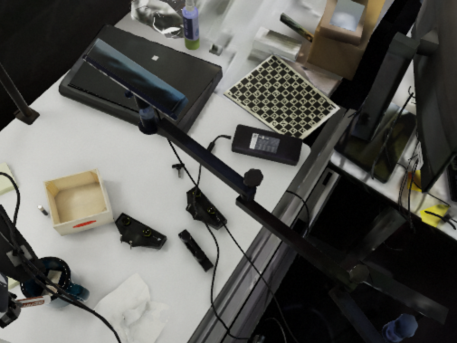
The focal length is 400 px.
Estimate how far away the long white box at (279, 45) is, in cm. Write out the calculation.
Real size ≈ 15.4 cm
Edge pixels: (255, 36), (298, 52)
Apparent size = sqrt((298 - 255)^2 + (52 - 36)^2) = 46 px
Distance = focal length * real size / apparent size = 400 * 15.4 / 46 = 133.9 cm
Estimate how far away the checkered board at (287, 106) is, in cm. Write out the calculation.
Real size ≈ 29.0 cm
Edge pixels: (248, 73), (315, 129)
Apparent size = sqrt((315 - 248)^2 + (129 - 73)^2) = 87 px
Distance = focal length * real size / apparent size = 400 * 29.0 / 87 = 133.3 cm
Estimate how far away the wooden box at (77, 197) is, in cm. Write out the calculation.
Real size ≈ 14.7 cm
Edge pixels: (71, 173), (85, 229)
Apparent size = sqrt((85 - 71)^2 + (229 - 173)^2) = 58 px
Distance = focal length * real size / apparent size = 400 * 14.7 / 58 = 101.4 cm
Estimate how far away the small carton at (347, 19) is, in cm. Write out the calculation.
Real size ≈ 12.7 cm
Edge pixels: (323, 15), (363, 23)
Apparent size = sqrt((363 - 323)^2 + (23 - 15)^2) = 41 px
Distance = focal length * real size / apparent size = 400 * 12.7 / 41 = 123.9 cm
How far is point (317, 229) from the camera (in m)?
1.978
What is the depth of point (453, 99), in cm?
83.3
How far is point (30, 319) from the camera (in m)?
0.939
